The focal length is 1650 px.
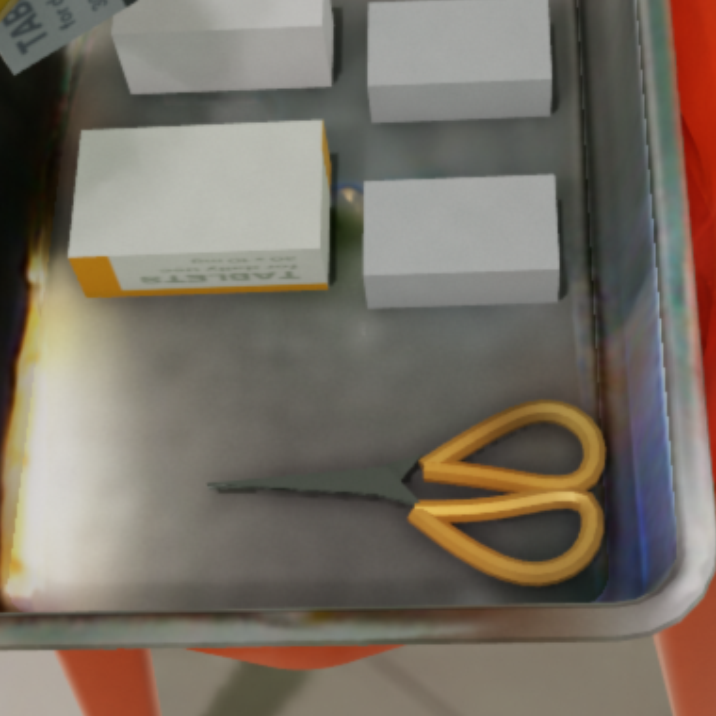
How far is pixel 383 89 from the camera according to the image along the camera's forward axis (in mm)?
717

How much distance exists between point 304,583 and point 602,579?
0.374ft

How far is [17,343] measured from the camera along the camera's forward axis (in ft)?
2.28

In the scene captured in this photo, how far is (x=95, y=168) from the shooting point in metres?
0.70

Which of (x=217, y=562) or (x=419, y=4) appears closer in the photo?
(x=217, y=562)

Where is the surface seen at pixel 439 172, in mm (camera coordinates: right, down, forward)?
(36, -81, 723)

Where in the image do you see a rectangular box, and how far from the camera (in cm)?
(247, 48), 72.7 cm

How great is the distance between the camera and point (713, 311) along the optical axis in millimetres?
678

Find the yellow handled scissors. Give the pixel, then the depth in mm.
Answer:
(438, 522), 633 mm

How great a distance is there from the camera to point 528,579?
0.62 metres

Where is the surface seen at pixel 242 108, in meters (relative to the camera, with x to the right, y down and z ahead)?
(-0.052, -0.113, 0.748)

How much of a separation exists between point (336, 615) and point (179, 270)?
187 mm

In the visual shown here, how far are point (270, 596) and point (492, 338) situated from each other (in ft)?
0.47

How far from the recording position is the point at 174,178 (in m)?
0.69

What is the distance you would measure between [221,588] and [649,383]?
18.2 centimetres

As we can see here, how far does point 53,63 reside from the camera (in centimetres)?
76.6

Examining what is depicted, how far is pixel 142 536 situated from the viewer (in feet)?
2.14

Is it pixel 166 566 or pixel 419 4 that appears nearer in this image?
pixel 166 566

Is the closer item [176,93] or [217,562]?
[217,562]
